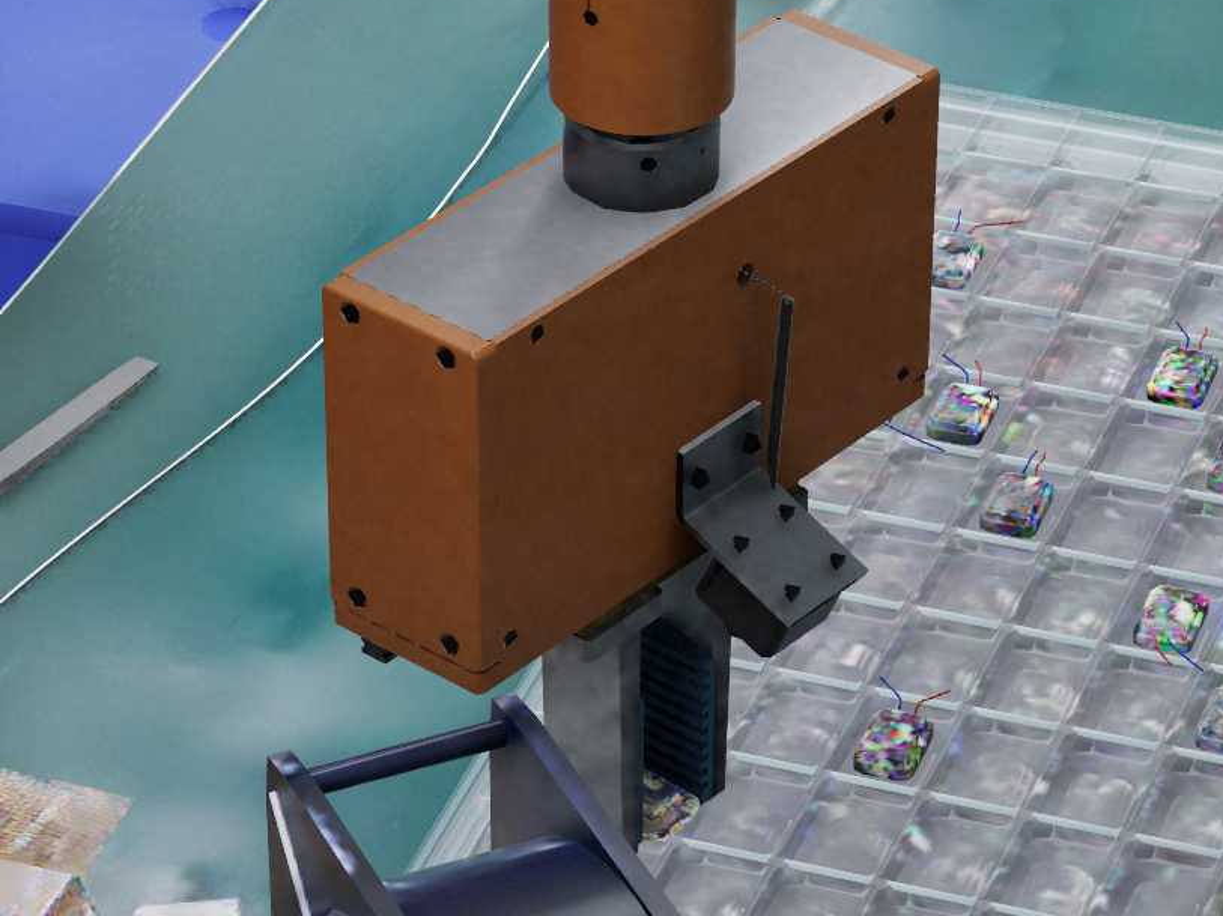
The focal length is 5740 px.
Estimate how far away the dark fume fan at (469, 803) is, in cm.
116.9
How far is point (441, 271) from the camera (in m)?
1.21
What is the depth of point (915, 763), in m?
1.37
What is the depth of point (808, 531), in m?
1.27
